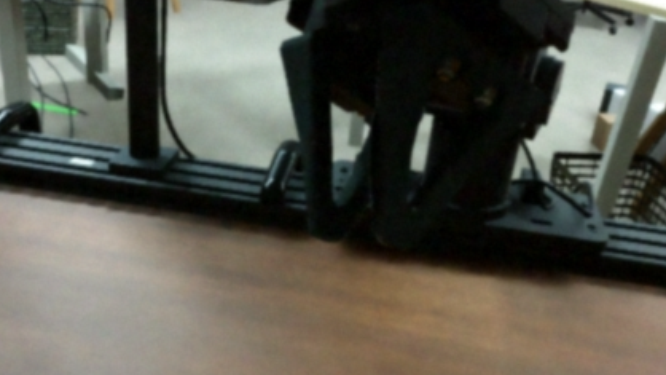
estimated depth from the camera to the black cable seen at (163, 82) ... 53.2 cm
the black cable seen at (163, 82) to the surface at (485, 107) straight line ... 33.3 cm
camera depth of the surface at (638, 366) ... 42.5 cm
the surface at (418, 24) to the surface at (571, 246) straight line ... 31.2 cm
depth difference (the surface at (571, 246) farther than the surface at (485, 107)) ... 23.9 cm
